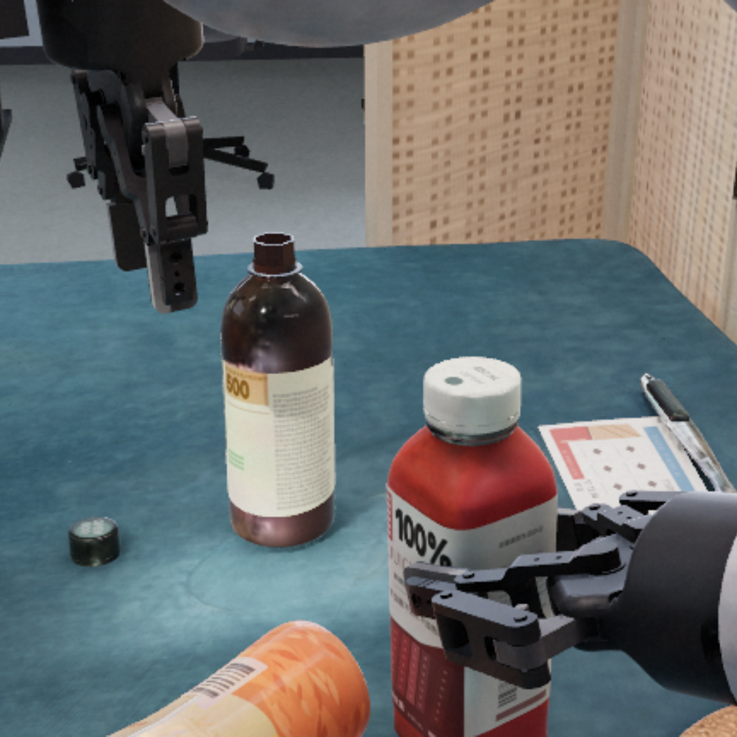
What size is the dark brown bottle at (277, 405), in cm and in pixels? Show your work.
Actual size ≈ 19.2 cm
Edges: (273, 232), (282, 547)
Apparent size = √((282 - 273)² + (547 - 232)²) = 315 px
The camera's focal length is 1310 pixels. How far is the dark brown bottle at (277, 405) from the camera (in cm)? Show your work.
Distance from the camera = focal length · actual size / apparent size = 1310 · 19.2 / 315 = 79.8 cm
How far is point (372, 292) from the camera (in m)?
1.226
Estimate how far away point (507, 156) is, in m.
1.556
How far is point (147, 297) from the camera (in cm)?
119.9
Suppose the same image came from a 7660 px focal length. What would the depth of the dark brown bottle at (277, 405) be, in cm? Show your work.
Distance from the camera = focal length · actual size / apparent size = 7660 · 19.2 / 315 = 466.9 cm
